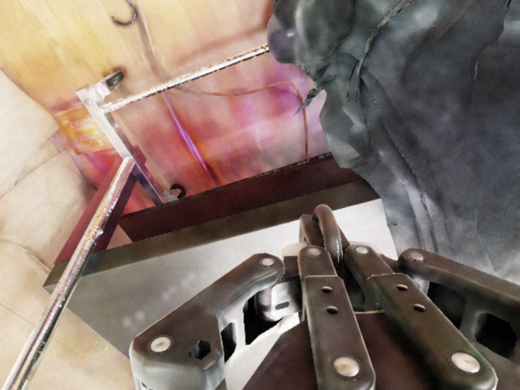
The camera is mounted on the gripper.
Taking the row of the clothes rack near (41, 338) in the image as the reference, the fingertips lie above it.
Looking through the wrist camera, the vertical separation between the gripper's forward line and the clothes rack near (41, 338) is 23.5 cm down.
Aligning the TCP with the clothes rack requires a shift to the left.
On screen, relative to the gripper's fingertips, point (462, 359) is lower.
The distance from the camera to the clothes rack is 41.7 cm.
